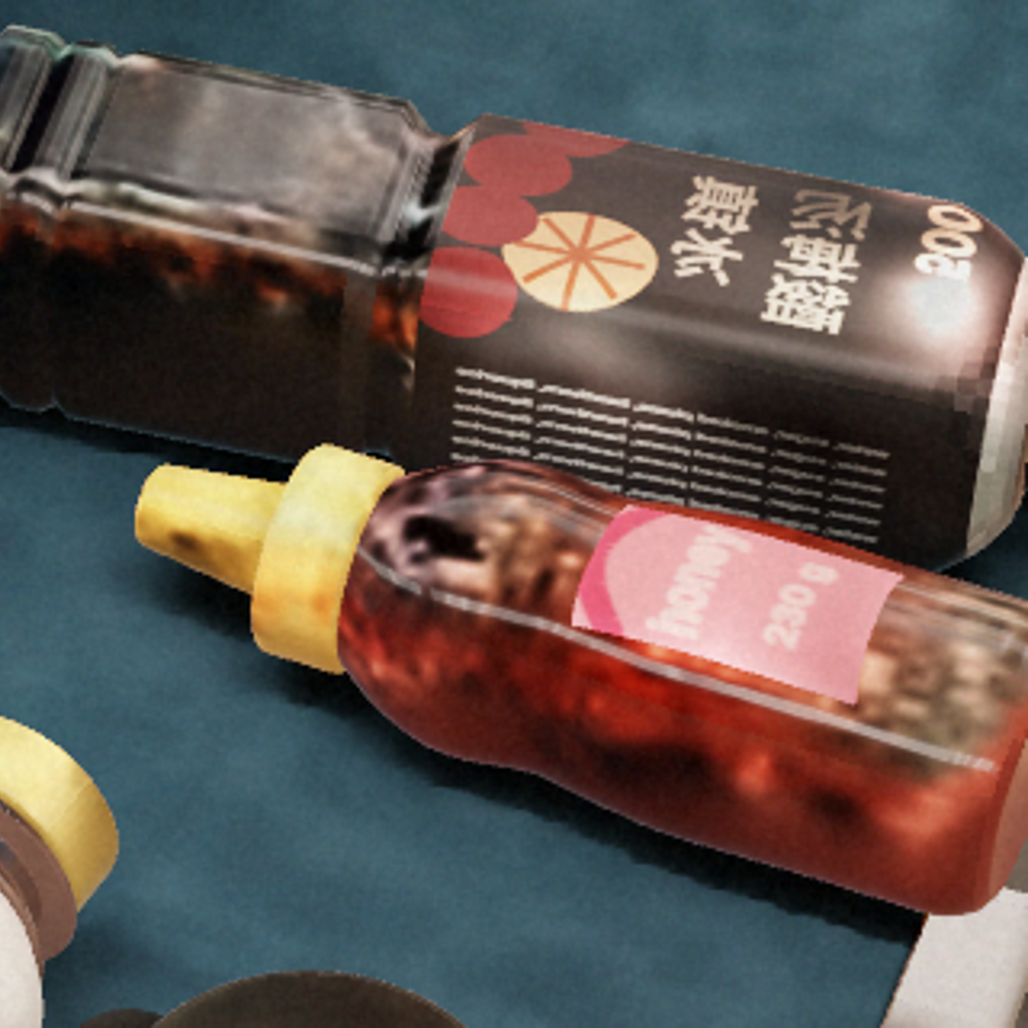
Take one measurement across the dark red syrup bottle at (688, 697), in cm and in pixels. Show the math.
Actual size ≈ 5.8 cm
Opposite edges: (649, 828), (744, 517)
Size in the image = √((744 - 649)² + (828 - 517)²) = 325 px
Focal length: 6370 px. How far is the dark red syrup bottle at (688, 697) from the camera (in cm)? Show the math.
Distance from the camera = focal length × actual size / size in the image = 6370 × 5.8 / 325 = 113.7 cm
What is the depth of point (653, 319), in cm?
114.6
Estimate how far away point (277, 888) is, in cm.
112.9
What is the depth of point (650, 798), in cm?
111.6
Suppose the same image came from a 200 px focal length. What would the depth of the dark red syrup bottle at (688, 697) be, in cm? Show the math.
Distance from the camera = focal length × actual size / size in the image = 200 × 5.8 / 325 = 3.6 cm
